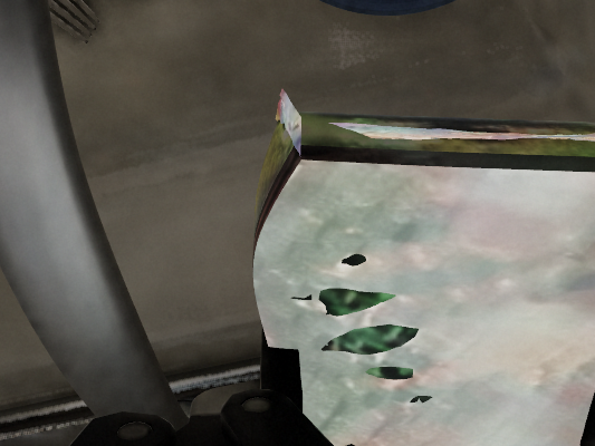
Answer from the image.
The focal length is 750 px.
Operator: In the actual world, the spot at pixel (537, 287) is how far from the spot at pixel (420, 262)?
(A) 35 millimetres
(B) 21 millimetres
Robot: B
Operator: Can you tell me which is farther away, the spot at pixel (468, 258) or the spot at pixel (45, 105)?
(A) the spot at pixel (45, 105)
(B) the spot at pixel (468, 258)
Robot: A
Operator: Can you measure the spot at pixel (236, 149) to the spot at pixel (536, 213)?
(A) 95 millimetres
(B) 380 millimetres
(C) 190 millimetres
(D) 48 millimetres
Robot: B
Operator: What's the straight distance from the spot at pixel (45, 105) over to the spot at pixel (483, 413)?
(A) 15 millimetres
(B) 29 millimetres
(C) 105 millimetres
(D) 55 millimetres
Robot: C
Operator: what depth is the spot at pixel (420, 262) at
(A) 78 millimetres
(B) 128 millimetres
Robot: B
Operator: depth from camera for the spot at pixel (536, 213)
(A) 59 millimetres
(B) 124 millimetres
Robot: B
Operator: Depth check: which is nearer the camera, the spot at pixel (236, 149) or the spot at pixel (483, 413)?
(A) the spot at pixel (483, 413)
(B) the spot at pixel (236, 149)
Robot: A
